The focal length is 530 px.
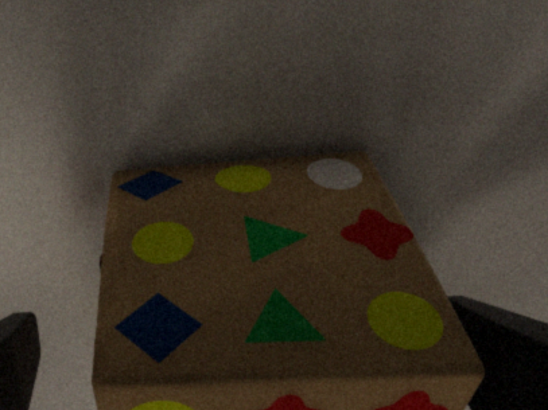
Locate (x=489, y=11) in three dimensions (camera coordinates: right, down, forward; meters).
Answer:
(0.038, -0.035, 0.105)

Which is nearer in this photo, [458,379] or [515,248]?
[458,379]

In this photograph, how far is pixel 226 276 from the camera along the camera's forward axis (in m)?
0.086

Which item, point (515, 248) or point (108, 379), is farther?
point (515, 248)

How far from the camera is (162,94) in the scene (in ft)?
0.340

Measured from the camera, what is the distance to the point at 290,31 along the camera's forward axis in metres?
0.101

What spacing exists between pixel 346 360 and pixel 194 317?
0.075 feet

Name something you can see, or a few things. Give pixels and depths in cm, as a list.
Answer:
- tan puzzle cube [206,381]: 7.1 cm

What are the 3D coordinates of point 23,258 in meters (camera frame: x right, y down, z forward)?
(-0.062, 0.013, 0.123)

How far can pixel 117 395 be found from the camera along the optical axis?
7.0cm

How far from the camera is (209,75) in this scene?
0.103 metres

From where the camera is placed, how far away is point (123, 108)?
10.4 centimetres

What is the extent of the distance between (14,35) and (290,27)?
0.050m

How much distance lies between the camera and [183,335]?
7.6 centimetres

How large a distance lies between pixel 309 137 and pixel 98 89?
0.045 metres

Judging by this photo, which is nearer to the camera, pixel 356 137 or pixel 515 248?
pixel 356 137

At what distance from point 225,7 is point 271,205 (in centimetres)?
3.7

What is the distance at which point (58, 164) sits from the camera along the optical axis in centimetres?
10.9
